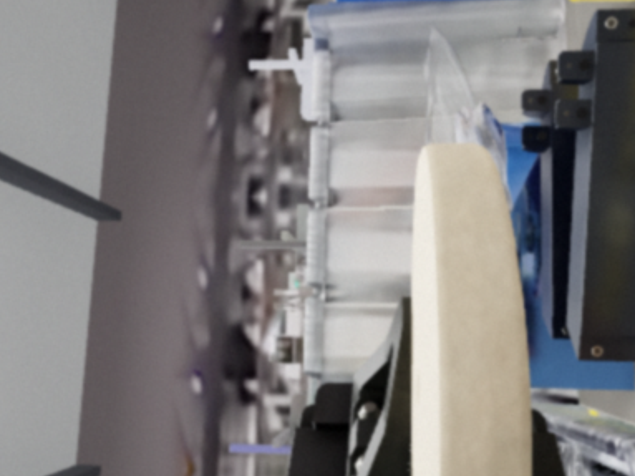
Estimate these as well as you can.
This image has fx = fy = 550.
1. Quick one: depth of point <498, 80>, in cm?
Approx. 67.3 cm.
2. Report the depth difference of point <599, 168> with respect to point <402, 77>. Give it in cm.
Approx. -38.3 cm.
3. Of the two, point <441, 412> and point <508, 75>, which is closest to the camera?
Point <441, 412>.
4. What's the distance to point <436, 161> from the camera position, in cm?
Approx. 8.9 cm.
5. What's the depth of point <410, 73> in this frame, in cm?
Approx. 71.1 cm.
